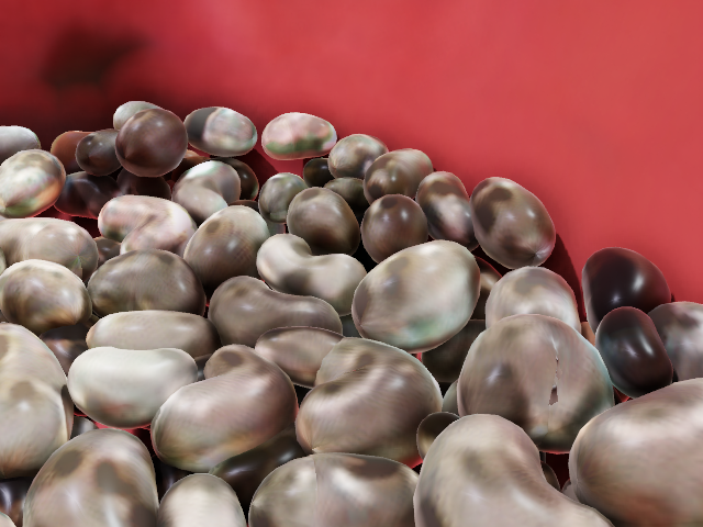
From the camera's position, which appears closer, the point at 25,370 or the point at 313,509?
the point at 313,509

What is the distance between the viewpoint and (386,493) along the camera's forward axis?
0.379ft

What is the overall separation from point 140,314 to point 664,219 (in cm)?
10.9

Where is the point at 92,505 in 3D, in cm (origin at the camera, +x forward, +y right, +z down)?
(11.0, -4.0, 3.7)

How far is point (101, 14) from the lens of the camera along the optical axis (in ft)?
0.76

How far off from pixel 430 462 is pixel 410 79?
12.5 centimetres

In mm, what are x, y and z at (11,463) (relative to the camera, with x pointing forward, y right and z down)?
(123, -58, 34)

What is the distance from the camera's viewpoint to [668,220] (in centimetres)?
14.2

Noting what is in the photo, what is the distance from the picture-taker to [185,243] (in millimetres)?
188

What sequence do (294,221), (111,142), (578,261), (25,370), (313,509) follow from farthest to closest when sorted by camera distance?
1. (111,142)
2. (294,221)
3. (578,261)
4. (25,370)
5. (313,509)

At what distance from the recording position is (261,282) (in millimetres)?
168

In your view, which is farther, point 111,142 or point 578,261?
point 111,142

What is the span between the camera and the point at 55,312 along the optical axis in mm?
155

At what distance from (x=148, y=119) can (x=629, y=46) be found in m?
0.13

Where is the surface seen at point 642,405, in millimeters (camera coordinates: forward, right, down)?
(98, 40, 19)

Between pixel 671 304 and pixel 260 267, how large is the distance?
0.304 ft

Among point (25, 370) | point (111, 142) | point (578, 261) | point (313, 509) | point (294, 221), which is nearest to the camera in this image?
point (313, 509)

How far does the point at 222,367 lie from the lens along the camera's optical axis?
0.14m

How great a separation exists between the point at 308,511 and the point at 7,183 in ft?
0.42

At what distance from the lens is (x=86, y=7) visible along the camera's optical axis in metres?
0.23

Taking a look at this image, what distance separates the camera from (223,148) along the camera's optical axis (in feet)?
0.71

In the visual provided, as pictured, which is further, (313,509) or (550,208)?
(550,208)

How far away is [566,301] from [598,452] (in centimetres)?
4.9
